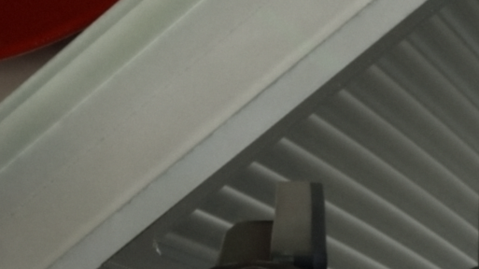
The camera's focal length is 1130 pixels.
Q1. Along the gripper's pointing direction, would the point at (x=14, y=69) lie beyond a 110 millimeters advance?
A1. yes

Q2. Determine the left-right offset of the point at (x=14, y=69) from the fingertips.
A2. 109 millimeters left

